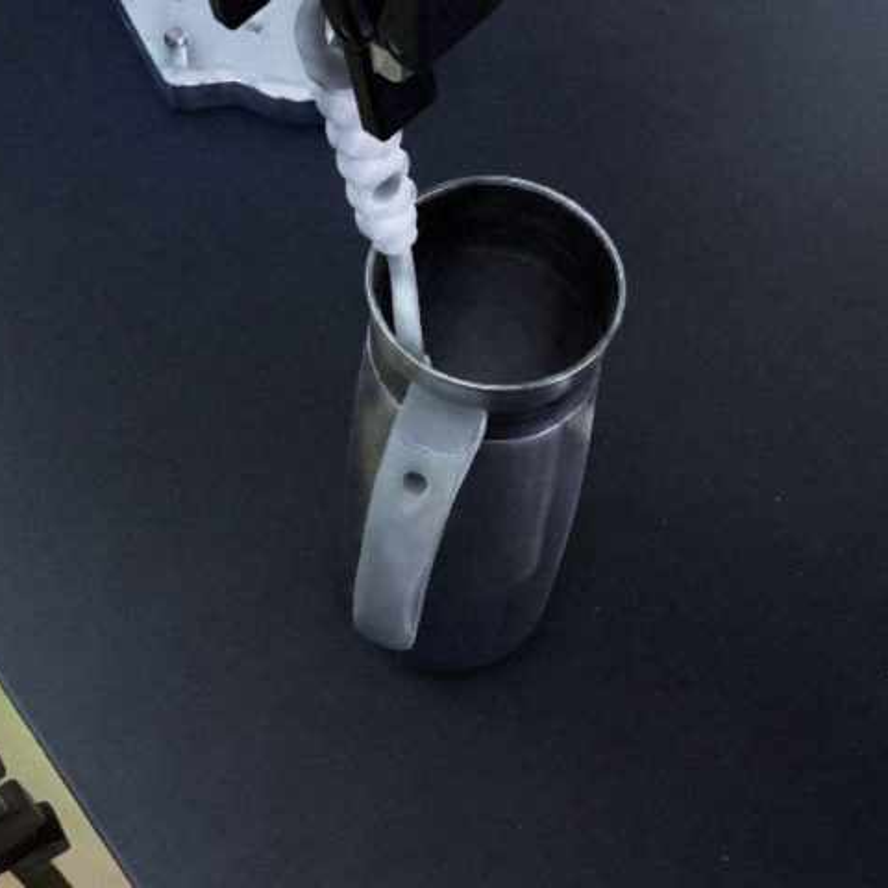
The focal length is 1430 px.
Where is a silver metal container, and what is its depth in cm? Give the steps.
Pixel: (448, 528)
Endpoints: (404, 661), (521, 179)
Size in the image = √((521 - 404)² + (661 - 179)²) = 496 px
True size ≈ 17.7 cm
Depth = focal length · true size / size in the image = 1430 · 17.7 / 496 = 51.0 cm
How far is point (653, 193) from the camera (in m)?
0.764
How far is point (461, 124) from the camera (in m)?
0.786
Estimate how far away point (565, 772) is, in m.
0.609
